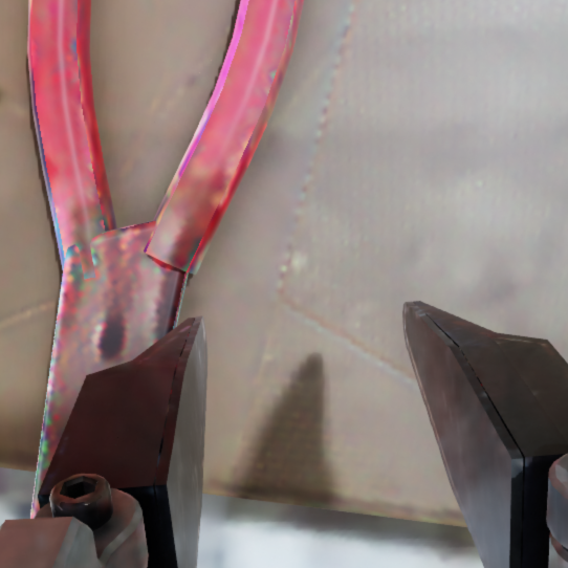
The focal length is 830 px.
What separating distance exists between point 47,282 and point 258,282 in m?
0.05

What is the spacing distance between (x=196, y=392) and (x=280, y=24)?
0.09 meters

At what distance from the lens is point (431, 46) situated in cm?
17.9

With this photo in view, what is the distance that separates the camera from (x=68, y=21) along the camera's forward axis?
0.549 feet

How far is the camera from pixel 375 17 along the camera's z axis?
0.18 metres

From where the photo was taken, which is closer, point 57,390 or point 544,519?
point 544,519

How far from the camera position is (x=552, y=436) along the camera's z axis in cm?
8.3

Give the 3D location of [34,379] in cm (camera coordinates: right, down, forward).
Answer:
(-5.6, 2.1, 18.4)

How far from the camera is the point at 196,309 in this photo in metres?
0.18

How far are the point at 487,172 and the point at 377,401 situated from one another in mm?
56

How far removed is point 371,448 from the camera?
18.3cm

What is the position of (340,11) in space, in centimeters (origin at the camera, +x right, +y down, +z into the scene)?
(1.2, -5.9, 17.9)

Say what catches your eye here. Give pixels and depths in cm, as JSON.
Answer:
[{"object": "red handled pliers", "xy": [119, 299], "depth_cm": 17.0}]

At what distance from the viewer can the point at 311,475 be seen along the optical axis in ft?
0.60

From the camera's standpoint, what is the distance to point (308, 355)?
182 mm
